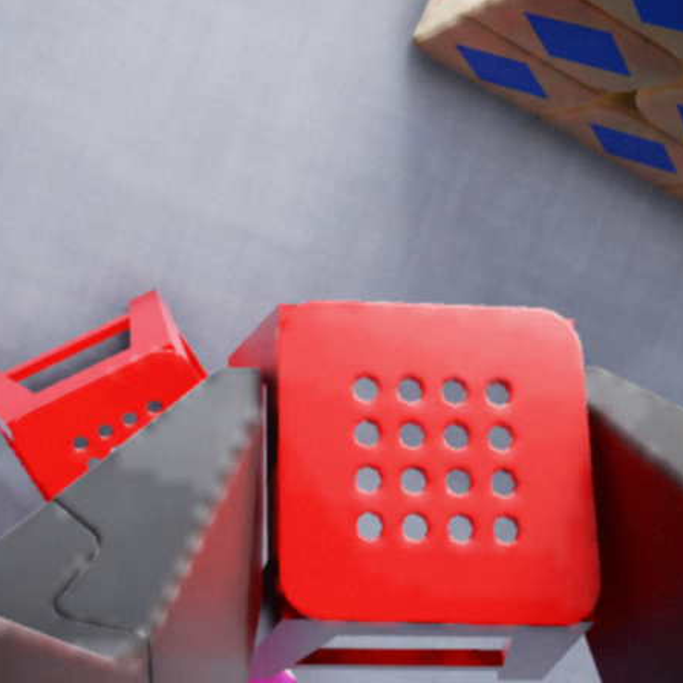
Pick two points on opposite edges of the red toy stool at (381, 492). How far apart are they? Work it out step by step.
Real size: about 2.6 cm
Edges: (266, 501), (592, 478)
Size in pixels = sqrt((592 - 266)^2 + (501 - 478)^2) = 327 px
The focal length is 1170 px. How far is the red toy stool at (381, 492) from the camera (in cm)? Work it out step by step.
Depth = focal length * real size / size in pixels = 1170 * 2.6 / 327 = 9.3 cm
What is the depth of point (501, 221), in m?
0.223
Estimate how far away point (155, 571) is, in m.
0.065
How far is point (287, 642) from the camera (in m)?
0.100
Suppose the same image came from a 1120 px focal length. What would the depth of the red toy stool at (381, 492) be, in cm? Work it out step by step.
Depth = focal length * real size / size in pixels = 1120 * 2.6 / 327 = 8.9 cm
